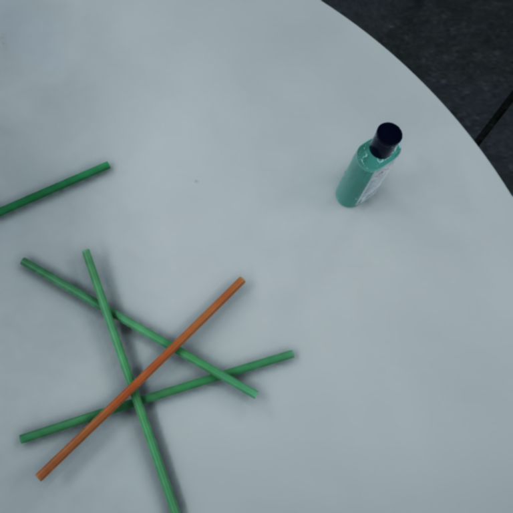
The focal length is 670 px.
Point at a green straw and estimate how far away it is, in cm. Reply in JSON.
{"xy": [206, 365], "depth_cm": 60.2}
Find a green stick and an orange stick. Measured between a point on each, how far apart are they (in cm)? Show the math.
Green stick: pixel (121, 356), depth ≈ 59.3 cm
Orange stick: pixel (58, 460), depth ≈ 54.7 cm
Gap across the image ≈ 8.9 cm
Depth gap = 59.3 − 54.7 = 4.6 cm
Distance = √(gap across the image² + depth gap²) = √(8.9² + 4.6²) = 10.0 cm
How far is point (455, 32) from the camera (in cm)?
174.2
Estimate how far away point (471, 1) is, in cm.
178.5
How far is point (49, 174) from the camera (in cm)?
66.4
